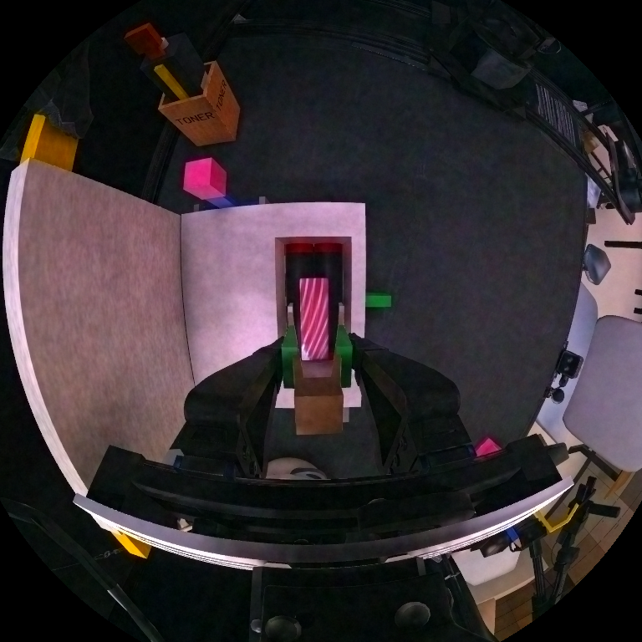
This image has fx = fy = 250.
A string stretched from the carton at (216,109) to the surface at (71,281) would measure 9.4 inches.
A string stretched from the surface at (311,83) to the striped block at (317,327) would measure 13.2 inches.
A string stretched from the surface at (550,222) to the surface at (112,239) would measure 21.6 inches.
A string stretched from the surface at (415,306) to the surface at (263,424) would measure 10.2 inches.
Checking the carton at (216,109) against the surface at (415,306), the farther from the camera turns out to be the surface at (415,306).
